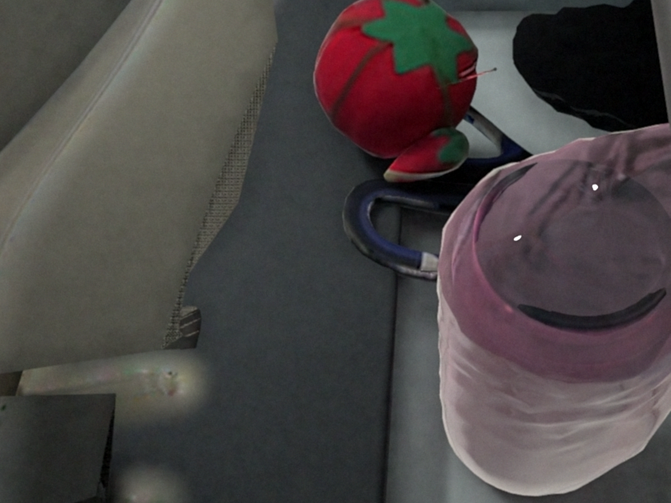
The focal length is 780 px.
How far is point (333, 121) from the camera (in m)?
0.23
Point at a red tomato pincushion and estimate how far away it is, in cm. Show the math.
Location: (390, 89)
Edges: (328, 119), (442, 8)
Size in the image = sqrt((442 - 328)^2 + (119 - 8)^2) = 159 px
Actual size ≈ 4.5 cm
Depth = focal length * actual size / size in the image = 780 * 4.5 / 159 = 22.1 cm
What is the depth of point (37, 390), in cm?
22.4
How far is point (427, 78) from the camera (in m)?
0.21
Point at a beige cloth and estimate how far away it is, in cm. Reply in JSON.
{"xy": [133, 147], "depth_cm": 17.9}
